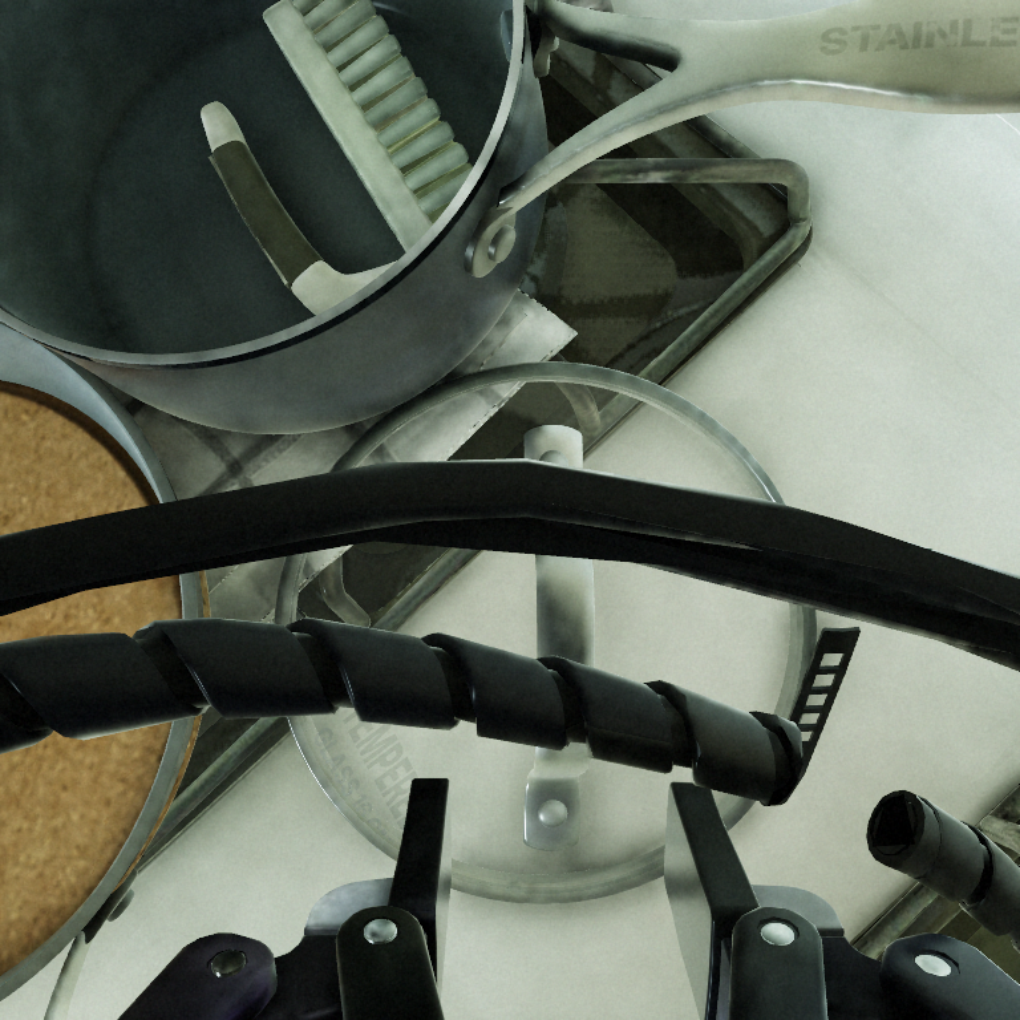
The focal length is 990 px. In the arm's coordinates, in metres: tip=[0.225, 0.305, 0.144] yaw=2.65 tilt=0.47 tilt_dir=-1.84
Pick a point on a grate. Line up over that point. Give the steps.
Grate: at (705, 171)
Where the gripper would land: (586, 772)
Error right in the image: about 0.042 m
Error up in the image: about 0.186 m
Image right, in the arm's axes = (cos(yaw), sin(yaw)) = (cos(2.65), sin(2.65)) = (-0.882, 0.472)
Image up, in the arm's axes = (-sin(yaw), cos(yaw)) = (-0.472, -0.882)
Move = error right * image right + error up * image up = 0.042 * (-0.882, 0.472) + 0.186 * (-0.472, -0.882) = (-0.125, -0.144) m
Goal = tip + move = (0.225, 0.305) + (-0.125, -0.144) = (0.100, 0.161) m
Distance to move = sqrt((-0.125)^2 + (-0.144)^2) = 0.191 m
Lined up already (within 0.02 m)? 0.191 >= 0.02, so no
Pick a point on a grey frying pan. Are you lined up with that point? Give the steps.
Grey frying pan: at (88, 914)
Where the gripper would land: (586, 772)
Error right in the image: about -0.122 m
Error up in the image: about -0.031 m
Image right, in the arm's axes = (cos(yaw), sin(yaw)) = (cos(2.65), sin(2.65)) = (-0.882, 0.472)
Image up, in the arm's axes = (-sin(yaw), cos(yaw)) = (-0.472, -0.882)
Move = error right * image right + error up * image up = -0.122 * (-0.882, 0.472) + (-0.031) * (-0.472, -0.882) = (0.122, -0.030) m
Goal = tip + move = (0.225, 0.305) + (0.122, -0.030) = (0.347, 0.275) m
Distance to move = sqrt(0.122^2 + (-0.030)^2) = 0.126 m
Lined up (within 0.02 m)? 0.126 >= 0.02, so no
